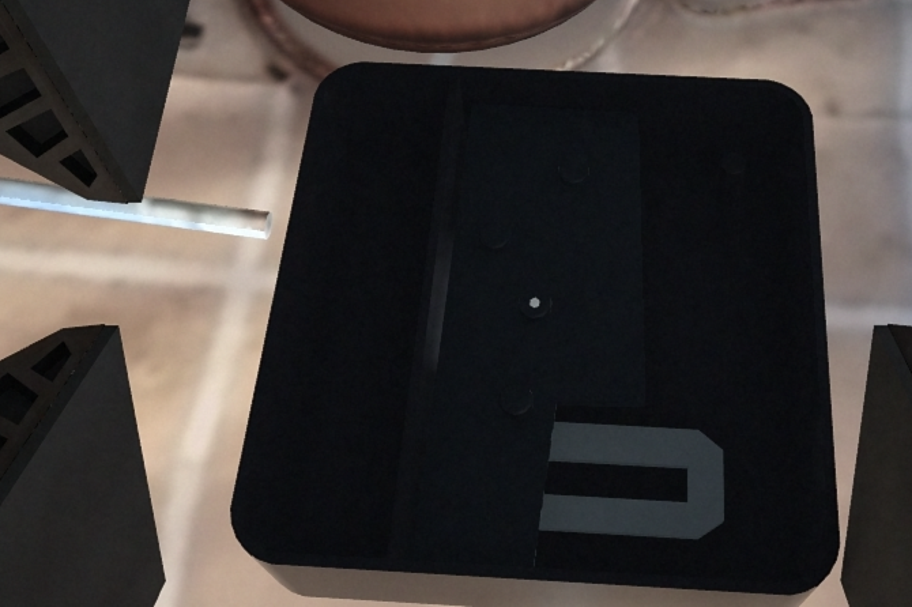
Q1. Along the gripper's axis, how far is the point at <686, 443> ahead of the jaws?
A1. 1.1 cm

Q2. What three-part shift, in the hand's frame, reaches the point at <671, 562>?
Options: right 1.7 cm / down 2.2 cm / forward 0.6 cm | right 1.7 cm / up 2.2 cm / forward 0.6 cm
A2. right 1.7 cm / down 2.2 cm / forward 0.6 cm

Q3. My fingers vs the point at <686, 443>: how far apart, left to right?
A3. right 1.8 cm

